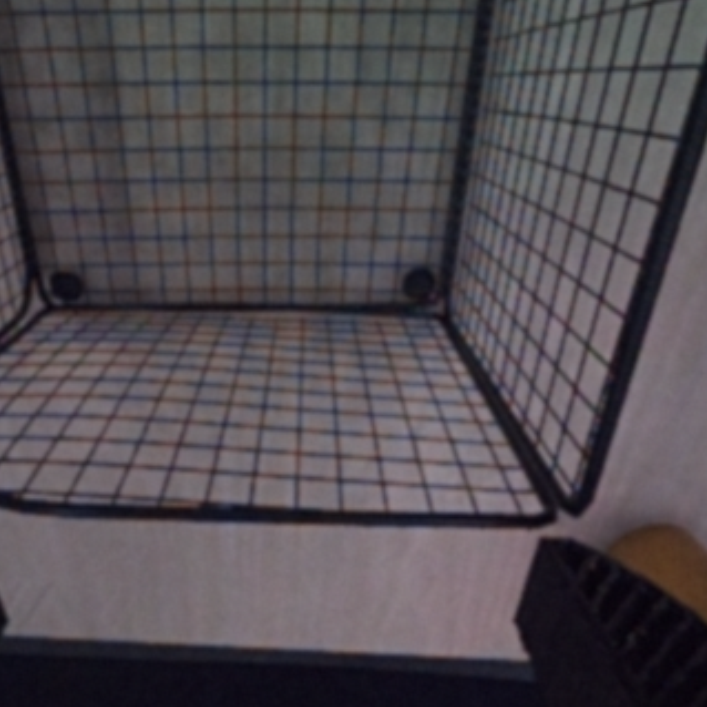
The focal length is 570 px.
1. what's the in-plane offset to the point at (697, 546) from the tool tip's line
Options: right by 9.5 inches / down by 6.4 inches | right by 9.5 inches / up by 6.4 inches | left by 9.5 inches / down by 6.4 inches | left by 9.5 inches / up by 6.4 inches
right by 9.5 inches / down by 6.4 inches
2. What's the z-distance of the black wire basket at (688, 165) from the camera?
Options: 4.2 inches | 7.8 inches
4.2 inches
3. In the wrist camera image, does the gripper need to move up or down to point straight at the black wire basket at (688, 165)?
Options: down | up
up
